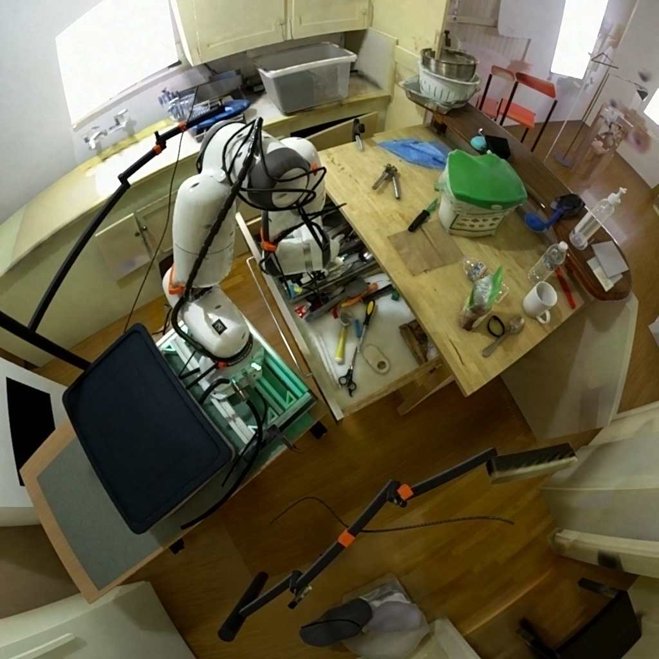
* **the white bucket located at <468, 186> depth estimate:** 80.8 cm
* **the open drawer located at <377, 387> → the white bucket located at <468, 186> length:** 67.1 cm
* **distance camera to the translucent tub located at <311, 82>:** 119.8 cm
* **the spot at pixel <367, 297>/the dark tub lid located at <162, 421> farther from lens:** The spot at pixel <367, 297>
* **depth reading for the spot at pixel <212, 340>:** 59.0 cm
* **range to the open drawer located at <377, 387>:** 101.1 cm
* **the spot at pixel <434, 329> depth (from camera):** 87.9 cm
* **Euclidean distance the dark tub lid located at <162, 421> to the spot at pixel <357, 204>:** 91.7 cm
